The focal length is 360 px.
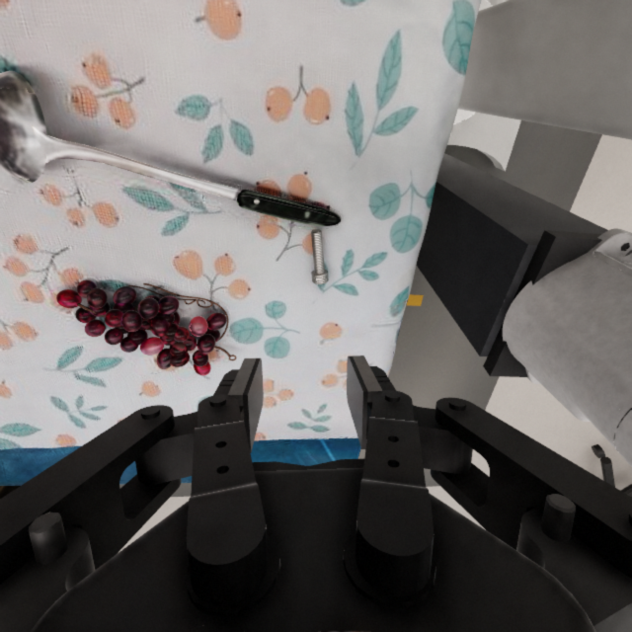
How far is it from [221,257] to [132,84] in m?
0.14

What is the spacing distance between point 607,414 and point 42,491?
34.9cm

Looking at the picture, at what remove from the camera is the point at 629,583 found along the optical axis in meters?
0.06

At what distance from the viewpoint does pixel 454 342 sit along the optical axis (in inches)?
50.43

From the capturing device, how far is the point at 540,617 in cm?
5.2

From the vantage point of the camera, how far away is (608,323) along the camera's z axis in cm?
29.4

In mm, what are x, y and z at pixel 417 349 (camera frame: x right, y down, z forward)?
(360, 118, 1287)

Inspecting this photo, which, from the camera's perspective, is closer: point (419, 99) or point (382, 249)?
point (419, 99)

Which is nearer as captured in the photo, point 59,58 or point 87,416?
point 59,58

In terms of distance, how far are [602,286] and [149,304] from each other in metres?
0.40

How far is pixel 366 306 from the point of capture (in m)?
0.37

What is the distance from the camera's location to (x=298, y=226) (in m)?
0.32

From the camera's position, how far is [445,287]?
0.52 m

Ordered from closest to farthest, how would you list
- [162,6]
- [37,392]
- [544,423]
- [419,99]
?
[162,6]
[419,99]
[37,392]
[544,423]

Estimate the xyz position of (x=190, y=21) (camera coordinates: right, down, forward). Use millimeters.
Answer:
(-84, -197, 242)

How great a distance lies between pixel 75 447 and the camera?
468 millimetres

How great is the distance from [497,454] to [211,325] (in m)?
0.30
